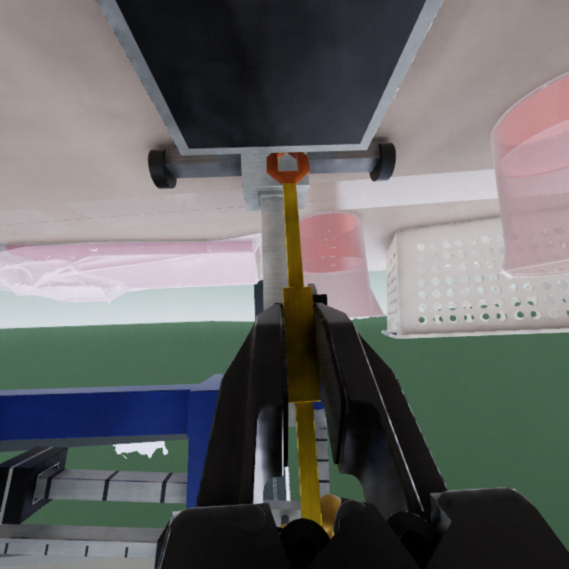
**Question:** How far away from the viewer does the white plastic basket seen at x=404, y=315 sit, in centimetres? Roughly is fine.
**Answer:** 33 cm

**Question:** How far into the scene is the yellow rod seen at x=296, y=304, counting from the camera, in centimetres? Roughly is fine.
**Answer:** 10 cm

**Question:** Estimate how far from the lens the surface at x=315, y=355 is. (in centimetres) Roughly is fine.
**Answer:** 9 cm

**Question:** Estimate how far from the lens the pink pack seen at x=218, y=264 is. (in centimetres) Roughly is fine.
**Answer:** 42 cm

